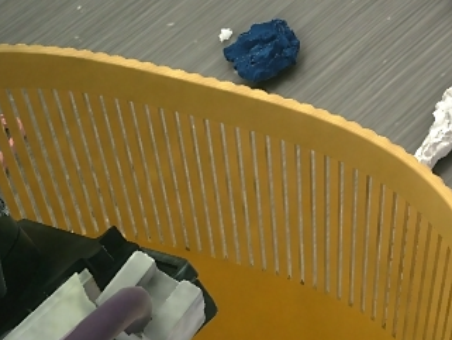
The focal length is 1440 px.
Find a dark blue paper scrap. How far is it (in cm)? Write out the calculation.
Position in the image: (266, 45)
Opposite edges: (233, 67), (294, 32)
Apparent size = √((294 - 233)² + (67 - 32)²) = 70 px
Actual size ≈ 4.3 cm
Depth = focal length × actual size / apparent size = 1440 × 4.3 / 70 = 88.5 cm
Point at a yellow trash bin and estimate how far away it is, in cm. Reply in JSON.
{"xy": [294, 326], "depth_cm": 57.2}
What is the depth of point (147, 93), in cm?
48.4
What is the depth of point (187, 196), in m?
0.526
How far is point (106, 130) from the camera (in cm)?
50.8
